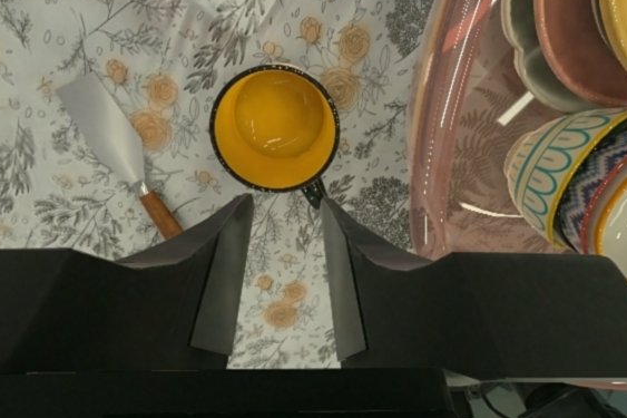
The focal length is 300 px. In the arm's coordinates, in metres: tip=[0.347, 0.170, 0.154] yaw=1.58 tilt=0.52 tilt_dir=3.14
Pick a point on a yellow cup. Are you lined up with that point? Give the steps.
Yellow cup: pixel (281, 146)
Going straight down, the gripper lands at: (289, 123)
Error right in the image: about -0.008 m
Error up in the image: about -0.021 m
Image right, in the arm's axes = (cos(yaw), sin(yaw)) = (cos(1.58), sin(1.58)) = (-0.009, 1.000)
Image up, in the arm's axes = (-sin(yaw), cos(yaw)) = (-1.000, -0.009)
Move = error right * image right + error up * image up = -0.008 * (-0.009, 1.000) + (-0.021) * (-1.000, -0.009) = (0.021, -0.008) m
Target = tip + move = (0.347, 0.170) + (0.021, -0.008) = (0.368, 0.162) m
Distance to move = sqrt(0.021^2 + (-0.008)^2) = 0.022 m
Lined up (within 0.02 m)? 0.022 >= 0.02, so no
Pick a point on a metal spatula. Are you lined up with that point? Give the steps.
Metal spatula: pixel (101, 125)
Going straight down, the gripper lands at: (289, 123)
Error right in the image: about -0.175 m
Error up in the image: about -0.003 m
Image right, in the arm's axes = (cos(yaw), sin(yaw)) = (cos(1.58), sin(1.58)) = (-0.009, 1.000)
Image up, in the arm's axes = (-sin(yaw), cos(yaw)) = (-1.000, -0.009)
Move = error right * image right + error up * image up = -0.175 * (-0.009, 1.000) + (-0.003) * (-1.000, -0.009) = (0.005, -0.175) m
Target = tip + move = (0.347, 0.170) + (0.005, -0.175) = (0.352, -0.005) m
Distance to move = sqrt(0.005^2 + (-0.175)^2) = 0.175 m
Lined up (within 0.02 m)? 0.175 >= 0.02, so no
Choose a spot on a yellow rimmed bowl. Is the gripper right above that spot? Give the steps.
Yellow rimmed bowl: pixel (534, 186)
Going straight down, the gripper lands at: (289, 123)
Error right in the image: about 0.193 m
Error up in the image: about -0.034 m
Image right, in the arm's axes = (cos(yaw), sin(yaw)) = (cos(1.58), sin(1.58)) = (-0.009, 1.000)
Image up, in the arm's axes = (-sin(yaw), cos(yaw)) = (-1.000, -0.009)
Move = error right * image right + error up * image up = 0.193 * (-0.009, 1.000) + (-0.034) * (-1.000, -0.009) = (0.032, 0.193) m
Target = tip + move = (0.347, 0.170) + (0.032, 0.193) = (0.379, 0.363) m
Distance to move = sqrt(0.032^2 + 0.193^2) = 0.196 m
Lined up (within 0.02 m)? 0.196 >= 0.02, so no
